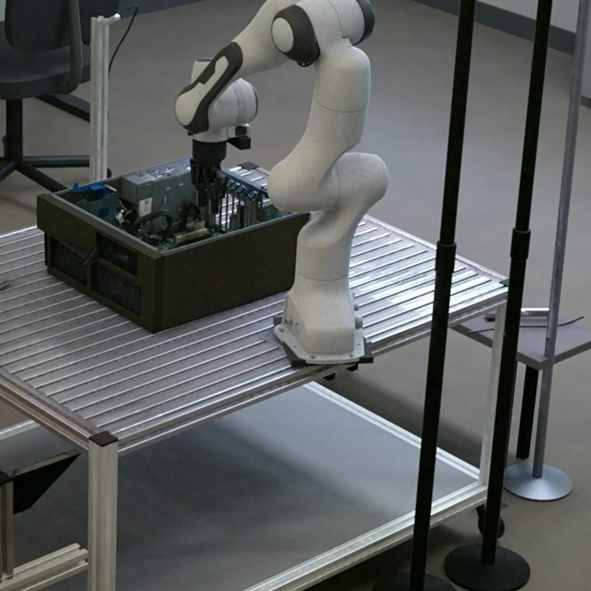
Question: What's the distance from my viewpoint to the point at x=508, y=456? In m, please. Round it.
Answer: Somewhere near 5.2 meters.

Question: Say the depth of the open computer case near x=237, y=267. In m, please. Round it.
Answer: Its depth is about 4.3 meters.

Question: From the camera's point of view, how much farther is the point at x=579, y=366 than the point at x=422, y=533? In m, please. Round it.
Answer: Roughly 1.2 meters farther from the camera.

